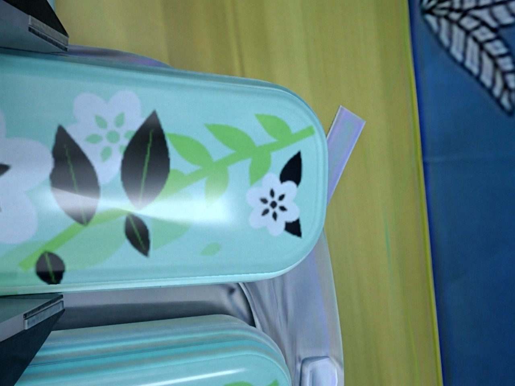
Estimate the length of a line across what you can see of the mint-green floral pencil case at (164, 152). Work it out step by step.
True span ~ 7.3 cm
Edge pixels: (164, 67), (164, 287)
Span in pixels = 287 - 67 = 220 px
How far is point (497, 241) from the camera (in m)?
0.295
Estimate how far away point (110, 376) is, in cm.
15.9
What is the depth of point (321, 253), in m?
0.255
